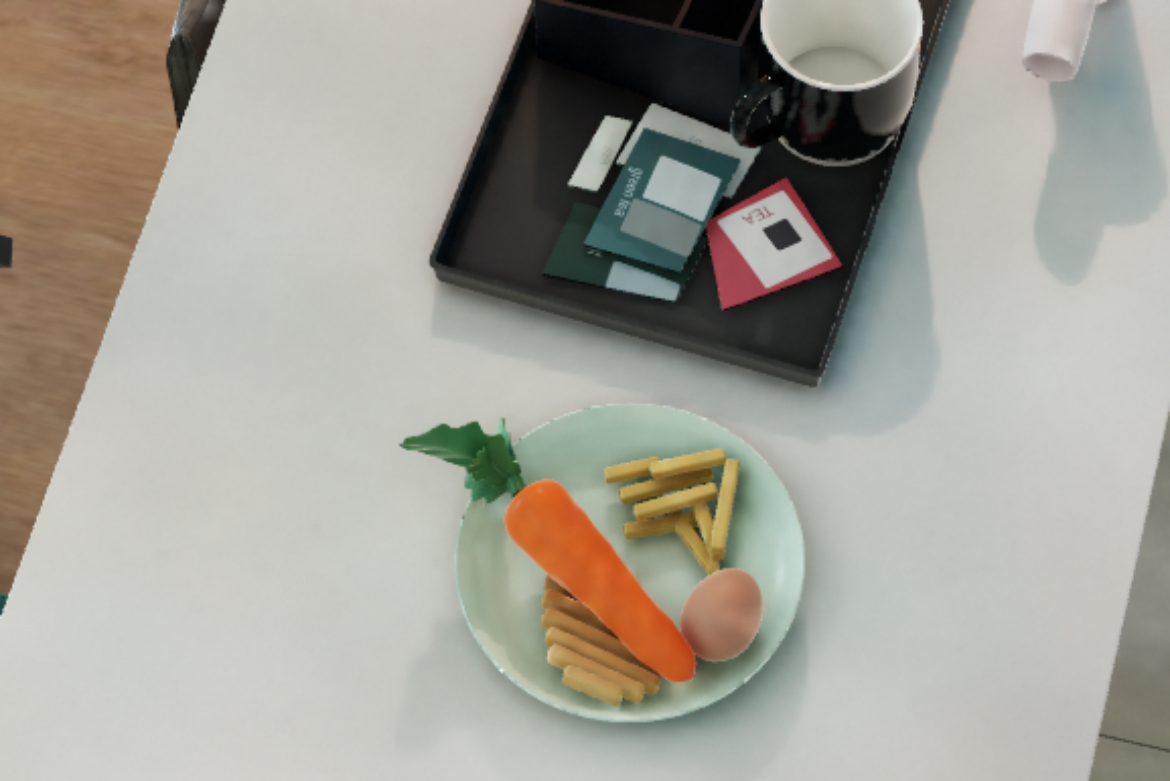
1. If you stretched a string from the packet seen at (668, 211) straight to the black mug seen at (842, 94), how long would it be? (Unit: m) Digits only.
0.13
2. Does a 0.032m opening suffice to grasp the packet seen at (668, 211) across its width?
No
